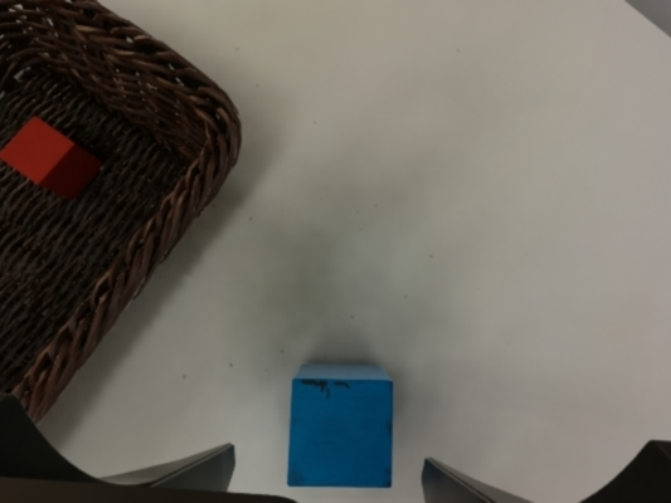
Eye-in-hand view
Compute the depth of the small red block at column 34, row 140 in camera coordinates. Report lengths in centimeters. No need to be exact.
About 21 centimeters.
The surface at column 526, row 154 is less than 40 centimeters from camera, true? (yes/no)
Yes.
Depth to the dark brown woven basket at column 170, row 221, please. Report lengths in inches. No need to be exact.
About 7 inches.
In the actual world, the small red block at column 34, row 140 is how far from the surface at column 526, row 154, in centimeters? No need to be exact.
About 30 centimeters.
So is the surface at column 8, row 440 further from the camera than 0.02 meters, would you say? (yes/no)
Yes.
